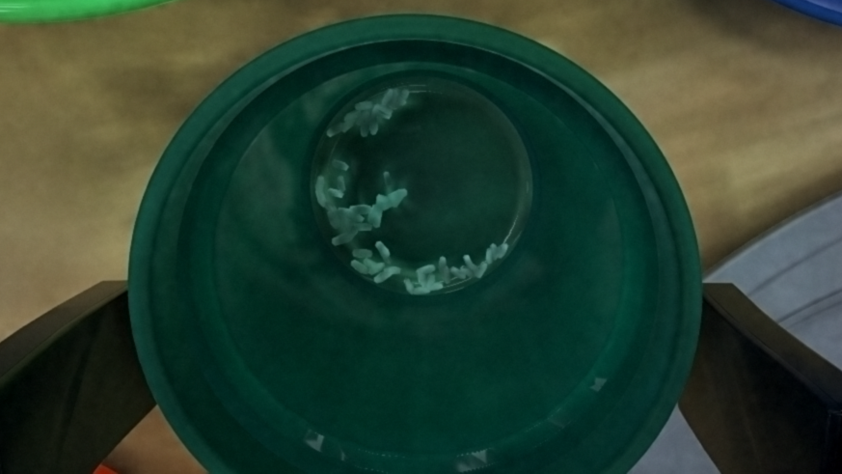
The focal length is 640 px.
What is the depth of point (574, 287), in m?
0.124
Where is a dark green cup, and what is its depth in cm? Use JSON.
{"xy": [386, 168], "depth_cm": 16.0}
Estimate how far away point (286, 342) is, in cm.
11.9
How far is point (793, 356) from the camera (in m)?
0.074
